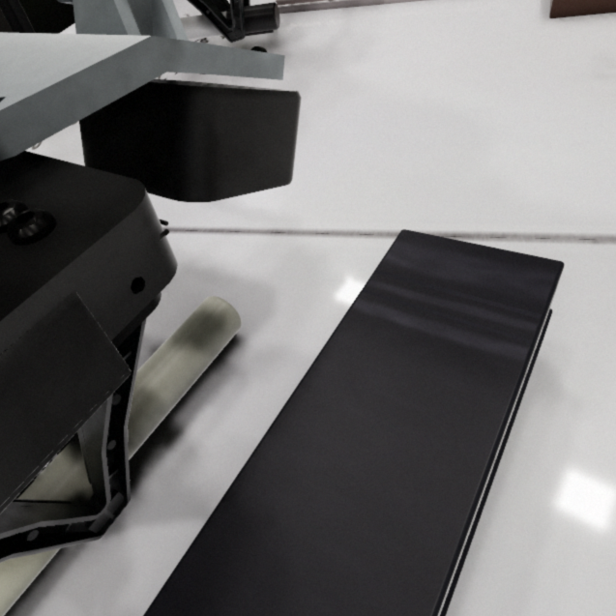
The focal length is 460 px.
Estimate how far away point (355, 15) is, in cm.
39.6
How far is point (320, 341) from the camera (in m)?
0.16
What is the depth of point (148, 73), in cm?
7.7
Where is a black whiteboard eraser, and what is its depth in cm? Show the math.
Position in the image: (431, 418)
Opposite edges: (277, 415), (470, 545)
Span in pixels = √((470 - 277)² + (545 - 415)²) = 233 px
Physical span ≈ 4.3 cm
Distance = focal length × physical span / span in pixels = 460 × 4.3 / 233 = 8.5 cm
